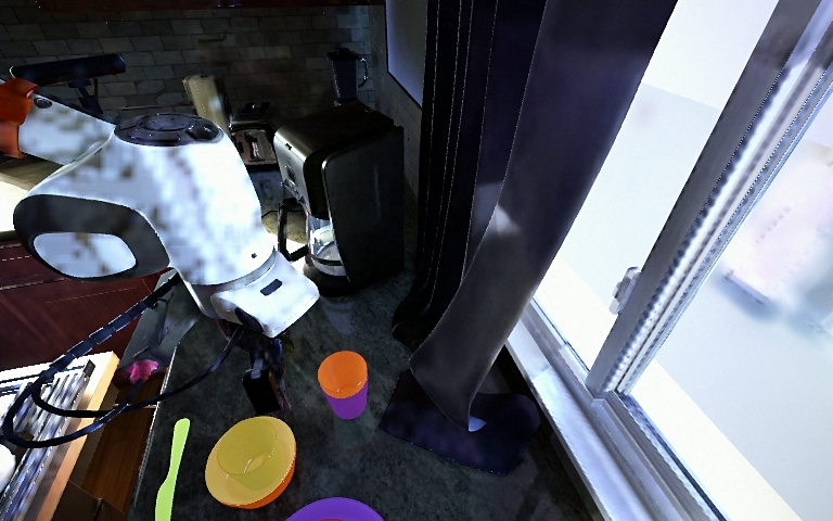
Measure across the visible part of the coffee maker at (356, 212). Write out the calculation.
Real size ≈ 39.3 cm
Opposite edges: (330, 108), (374, 284)
Apparent size = √((374 - 330)² + (284 - 108)²) = 181 px
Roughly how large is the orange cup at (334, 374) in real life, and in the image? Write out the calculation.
Real size ≈ 7.8 cm
Opposite edges: (318, 374), (366, 374)
Apparent size = 366 - 318 = 48 px
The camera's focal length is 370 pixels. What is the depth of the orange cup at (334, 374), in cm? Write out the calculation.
Depth = focal length · real size / apparent size = 370 · 7.8 / 48 = 60.1 cm
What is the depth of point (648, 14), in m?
0.244
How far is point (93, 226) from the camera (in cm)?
27.3
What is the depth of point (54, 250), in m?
0.283
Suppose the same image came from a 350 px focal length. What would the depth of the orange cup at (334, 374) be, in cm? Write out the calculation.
Depth = focal length · real size / apparent size = 350 · 7.8 / 48 = 56.9 cm
